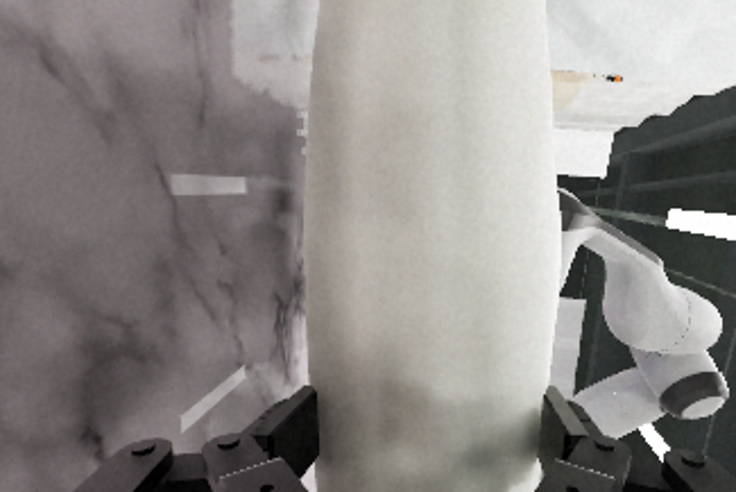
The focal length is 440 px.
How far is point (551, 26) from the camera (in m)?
1.095
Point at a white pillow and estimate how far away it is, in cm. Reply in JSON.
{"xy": [444, 416], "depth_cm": 11.4}
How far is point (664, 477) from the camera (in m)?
0.104
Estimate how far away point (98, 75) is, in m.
0.130
